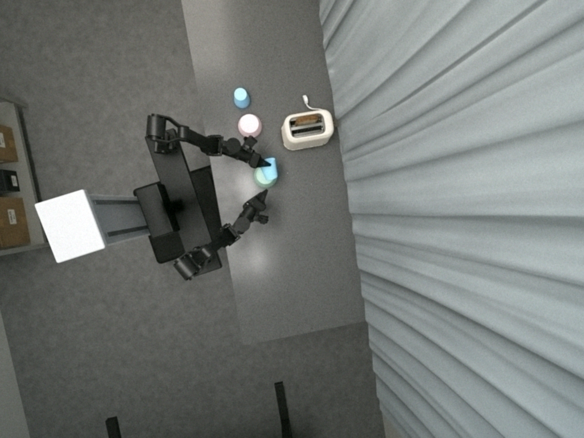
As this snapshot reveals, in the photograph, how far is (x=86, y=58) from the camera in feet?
6.825

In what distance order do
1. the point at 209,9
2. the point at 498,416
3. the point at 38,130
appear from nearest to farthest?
the point at 498,416 → the point at 209,9 → the point at 38,130

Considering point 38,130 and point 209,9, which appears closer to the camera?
point 209,9

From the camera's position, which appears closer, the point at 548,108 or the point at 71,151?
the point at 548,108

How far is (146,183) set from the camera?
2.157 meters

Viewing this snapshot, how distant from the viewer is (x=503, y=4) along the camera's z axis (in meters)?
0.554

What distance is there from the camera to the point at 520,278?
0.629 meters

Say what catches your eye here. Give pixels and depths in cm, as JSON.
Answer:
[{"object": "pink bowl", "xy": [253, 122], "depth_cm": 137.2}, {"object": "cream toaster", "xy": [325, 121], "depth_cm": 128.4}]

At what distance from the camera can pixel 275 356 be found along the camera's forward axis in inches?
90.68

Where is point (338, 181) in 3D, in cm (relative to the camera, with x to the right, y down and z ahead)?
(23.8, -19.2, 146.6)

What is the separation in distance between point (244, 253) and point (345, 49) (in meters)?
1.036

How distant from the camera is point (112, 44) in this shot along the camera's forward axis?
6.856 ft

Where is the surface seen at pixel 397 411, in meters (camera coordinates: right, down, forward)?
(0.495, 0.905, 1.355)

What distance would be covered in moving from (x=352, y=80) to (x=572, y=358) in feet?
3.719

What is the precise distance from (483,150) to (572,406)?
21.18 inches

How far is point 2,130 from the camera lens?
1.883 m

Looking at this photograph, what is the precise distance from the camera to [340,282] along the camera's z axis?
1492 millimetres

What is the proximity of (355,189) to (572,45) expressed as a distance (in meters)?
0.959
